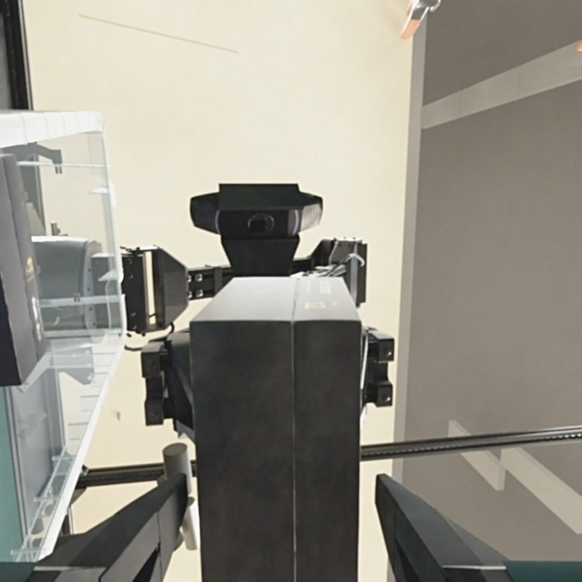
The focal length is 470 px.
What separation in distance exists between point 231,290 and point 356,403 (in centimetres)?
7.4

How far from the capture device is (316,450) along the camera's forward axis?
5.60 inches

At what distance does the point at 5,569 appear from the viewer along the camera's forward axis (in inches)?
3.56

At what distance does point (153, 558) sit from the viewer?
0.138 meters

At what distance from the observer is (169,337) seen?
27.3 cm

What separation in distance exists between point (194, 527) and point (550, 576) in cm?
64.9

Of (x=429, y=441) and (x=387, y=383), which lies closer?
(x=387, y=383)

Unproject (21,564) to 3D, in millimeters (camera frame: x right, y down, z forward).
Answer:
(-52, 53, 92)

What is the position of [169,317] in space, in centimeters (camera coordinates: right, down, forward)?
(-14.9, 3.3, 57.7)

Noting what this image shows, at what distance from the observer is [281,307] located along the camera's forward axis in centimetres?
15.4

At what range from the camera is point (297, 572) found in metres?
0.150

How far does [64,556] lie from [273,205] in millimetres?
232

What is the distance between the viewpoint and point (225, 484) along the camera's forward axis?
0.145 meters

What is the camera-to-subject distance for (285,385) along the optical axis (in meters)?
0.139

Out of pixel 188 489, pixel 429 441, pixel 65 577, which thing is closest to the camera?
pixel 65 577

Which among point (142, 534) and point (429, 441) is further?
point (429, 441)

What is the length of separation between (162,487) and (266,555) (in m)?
0.039
